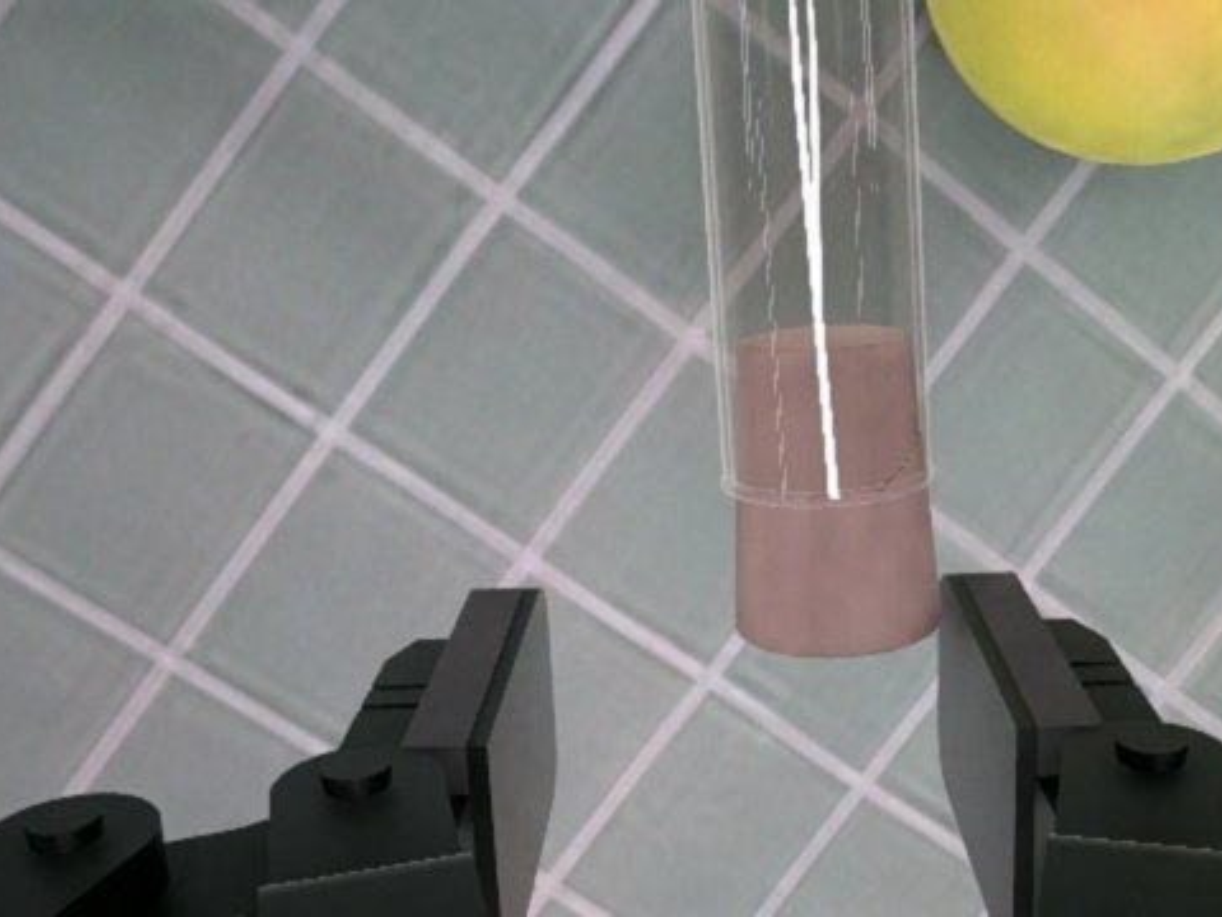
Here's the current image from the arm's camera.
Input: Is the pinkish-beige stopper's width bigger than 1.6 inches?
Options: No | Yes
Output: No
